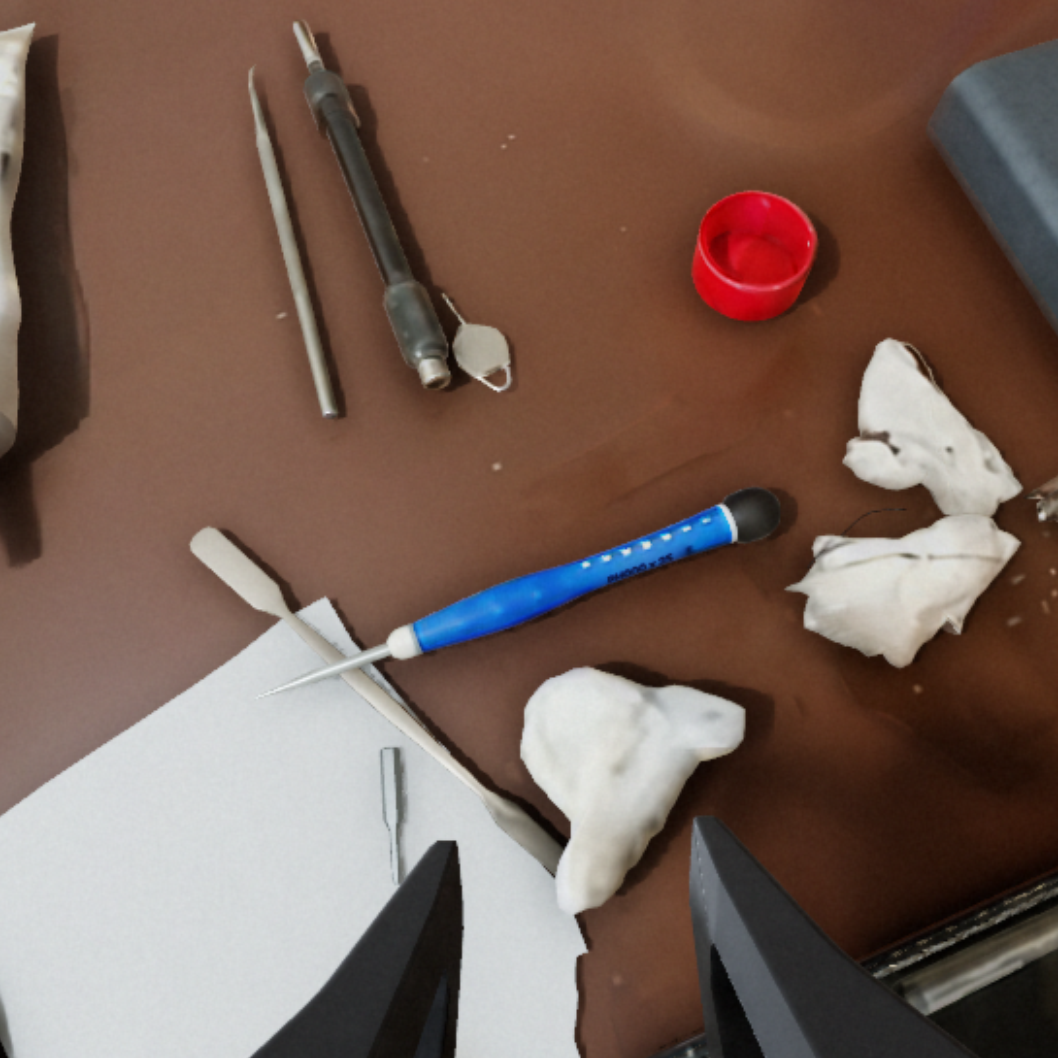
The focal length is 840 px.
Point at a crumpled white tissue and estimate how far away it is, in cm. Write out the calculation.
Position in the image: (618, 736)
Edges: (528, 704), (665, 819)
Size in the image = √((665 − 528)² + (819 − 704)²) = 179 px
Actual size ≈ 3.7 cm
Depth = focal length × actual size / size in the image = 840 × 3.7 / 179 = 17.4 cm
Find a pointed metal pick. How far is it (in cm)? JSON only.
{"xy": [305, 309], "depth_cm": 22.0}
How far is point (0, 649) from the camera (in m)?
0.195
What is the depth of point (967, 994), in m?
0.169
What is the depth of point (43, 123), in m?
0.244
